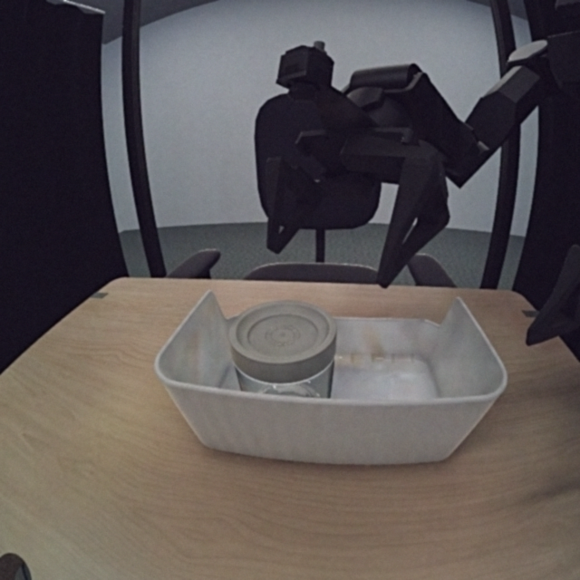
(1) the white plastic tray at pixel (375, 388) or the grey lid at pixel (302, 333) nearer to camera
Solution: grey lid
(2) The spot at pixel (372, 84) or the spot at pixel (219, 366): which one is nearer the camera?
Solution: spot at pixel (372, 84)
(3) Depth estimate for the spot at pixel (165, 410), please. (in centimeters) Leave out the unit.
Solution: 24
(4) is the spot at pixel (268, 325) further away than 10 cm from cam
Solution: yes
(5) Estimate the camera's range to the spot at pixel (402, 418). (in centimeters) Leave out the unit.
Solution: 14
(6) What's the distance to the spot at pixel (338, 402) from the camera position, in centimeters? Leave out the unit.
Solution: 14
